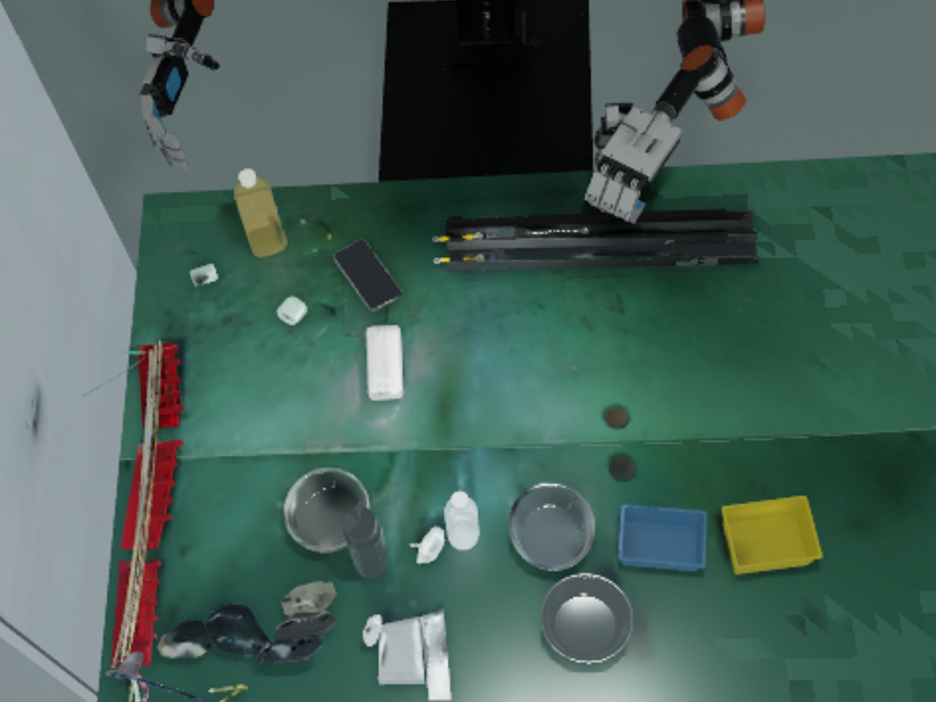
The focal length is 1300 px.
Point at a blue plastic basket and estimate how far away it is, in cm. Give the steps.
Pixel: (687, 540)
Edges: (618, 534), (705, 541)
Apparent size = √((705 - 618)² + (541 - 534)²) = 87 px
True size ≈ 14.9 cm
Distance = focal length × true size / apparent size = 1300 × 14.9 / 87 = 222.6 cm
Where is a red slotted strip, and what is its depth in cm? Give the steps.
Pixel: (159, 484)
Edges: (153, 549), (170, 440)
Apparent size = √((170 - 153)² + (549 - 440)²) = 110 px
True size ≈ 20.7 cm
Distance = focal length × true size / apparent size = 1300 × 20.7 / 110 = 244.6 cm
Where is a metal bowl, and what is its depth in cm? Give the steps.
Pixel: (585, 601)
Edges: (539, 617), (632, 617)
Apparent size = 632 - 539 = 93 px
True size ≈ 15.6 cm
Distance = focal length × true size / apparent size = 1300 × 15.6 / 93 = 218.1 cm
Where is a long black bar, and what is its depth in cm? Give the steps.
Pixel: (677, 225)
Edges: (446, 228), (751, 220)
Apparent size = √((751 - 446)² + (228 - 220)²) = 305 px
True size ≈ 60.0 cm
Distance = focal length × true size / apparent size = 1300 × 60.0 / 305 = 255.7 cm
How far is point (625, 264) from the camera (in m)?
2.534
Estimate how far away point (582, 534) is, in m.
2.321
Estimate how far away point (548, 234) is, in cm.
258.7
